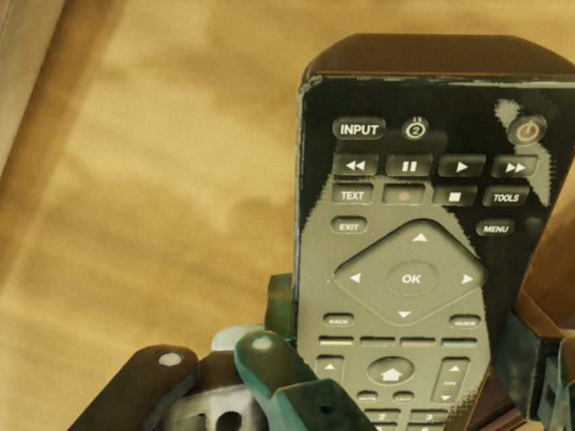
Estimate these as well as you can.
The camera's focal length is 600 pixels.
(1) What's the distance from my viewpoint to pixel (523, 179)? No need to be exact.
Solution: ~0.12 m
(2) From where this photo was taken, how far away is the black remote control at (455, 120)? No need to be exact.
Solution: ~0.11 m
(3) What's the distance from my viewpoint to pixel (282, 287)? No need to be exact.
Solution: ~0.16 m
(4) Can you tell how far pixel (527, 368) is from the camera? No need to be exact.
Solution: ~0.14 m
(5) Tell me how far into the scene pixel (167, 317) sits, measured from the camera. No need to be exact.
Solution: ~0.37 m
(6) Which is farther from the spot the photo was taken from, pixel (474, 223) or pixel (554, 259)?
Solution: pixel (554, 259)
(7) The black remote control at (455, 120) to pixel (554, 259), how far? No need to be exact.
Solution: ~0.25 m
(8) How far from pixel (167, 317) is pixel (282, 287)? No need to be exact.
Solution: ~0.23 m
